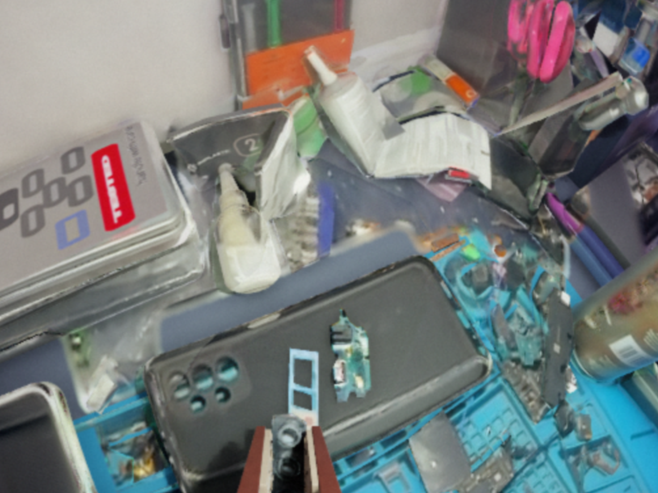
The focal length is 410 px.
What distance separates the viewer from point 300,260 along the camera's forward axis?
245mm

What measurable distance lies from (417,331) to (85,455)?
0.633 ft

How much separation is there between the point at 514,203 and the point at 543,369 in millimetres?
116

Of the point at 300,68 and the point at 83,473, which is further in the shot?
the point at 300,68

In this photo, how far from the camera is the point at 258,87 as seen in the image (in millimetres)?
260

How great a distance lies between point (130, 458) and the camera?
7.05 inches

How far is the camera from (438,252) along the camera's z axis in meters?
0.259

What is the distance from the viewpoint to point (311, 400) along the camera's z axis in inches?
7.69

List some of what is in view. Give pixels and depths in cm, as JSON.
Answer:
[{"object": "spray can", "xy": [621, 323], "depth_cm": 18.1}, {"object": "screen box", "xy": [80, 228], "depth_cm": 18.8}, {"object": "black phone case", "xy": [236, 382], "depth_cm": 19.6}]

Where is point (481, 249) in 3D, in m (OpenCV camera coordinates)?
(0.101, 0.003, 0.262)

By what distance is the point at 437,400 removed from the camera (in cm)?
19.9

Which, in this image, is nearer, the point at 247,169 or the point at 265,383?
the point at 265,383

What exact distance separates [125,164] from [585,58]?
347 millimetres

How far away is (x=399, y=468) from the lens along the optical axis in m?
0.191

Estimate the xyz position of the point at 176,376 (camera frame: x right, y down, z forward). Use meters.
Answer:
(-0.077, 0.067, 0.194)

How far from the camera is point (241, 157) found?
27.0cm

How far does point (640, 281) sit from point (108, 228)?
27.4 centimetres

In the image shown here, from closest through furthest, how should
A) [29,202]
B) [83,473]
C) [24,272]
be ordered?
[83,473], [24,272], [29,202]
